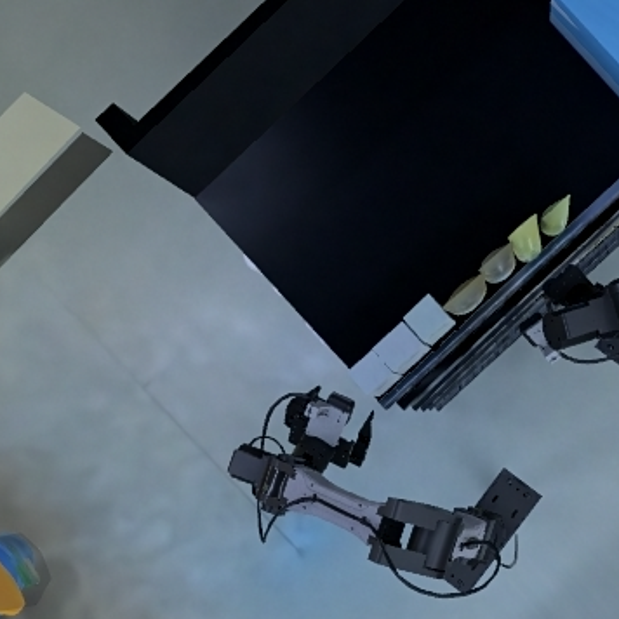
please estimate depth for the point at (578,489)
In m, please.
=> Roughly 3.29 m
Depth estimate for the white box at (433,322), please. In m, please.
=> Roughly 1.83 m
I'd like the distance from the camera to the point at (498,393). In m, please.
=> Roughly 3.34 m
Let me check the distance from the point at (498,393) to the white box at (433,322). In m, please.
=> Roughly 1.55 m
